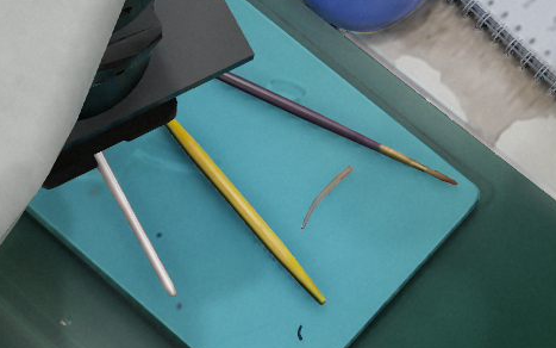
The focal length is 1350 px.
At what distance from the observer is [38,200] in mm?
540

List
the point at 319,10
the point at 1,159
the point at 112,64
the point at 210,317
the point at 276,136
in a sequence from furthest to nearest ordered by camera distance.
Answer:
the point at 319,10 > the point at 276,136 > the point at 210,317 > the point at 112,64 > the point at 1,159

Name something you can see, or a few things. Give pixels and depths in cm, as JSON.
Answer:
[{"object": "purple paintbrush", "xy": [362, 141], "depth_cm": 55.9}]

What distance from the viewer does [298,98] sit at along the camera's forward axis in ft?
1.869

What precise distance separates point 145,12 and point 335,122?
0.696ft

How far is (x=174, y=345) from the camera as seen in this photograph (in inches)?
20.86

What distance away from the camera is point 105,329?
1.740ft

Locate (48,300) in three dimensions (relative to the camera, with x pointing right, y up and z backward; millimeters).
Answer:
(-90, -50, -534)

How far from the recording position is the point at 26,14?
0.752 ft

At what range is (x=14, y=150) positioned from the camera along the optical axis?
0.709 ft

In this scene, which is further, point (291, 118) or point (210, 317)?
point (291, 118)

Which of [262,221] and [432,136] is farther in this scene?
[432,136]

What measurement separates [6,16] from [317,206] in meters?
0.330

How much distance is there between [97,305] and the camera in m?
0.534

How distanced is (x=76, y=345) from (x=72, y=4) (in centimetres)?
30.9

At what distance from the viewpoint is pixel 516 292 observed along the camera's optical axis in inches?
21.67

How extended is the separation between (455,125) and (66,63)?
369 millimetres

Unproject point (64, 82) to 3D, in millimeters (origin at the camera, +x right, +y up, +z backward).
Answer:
(-36, 15, -228)
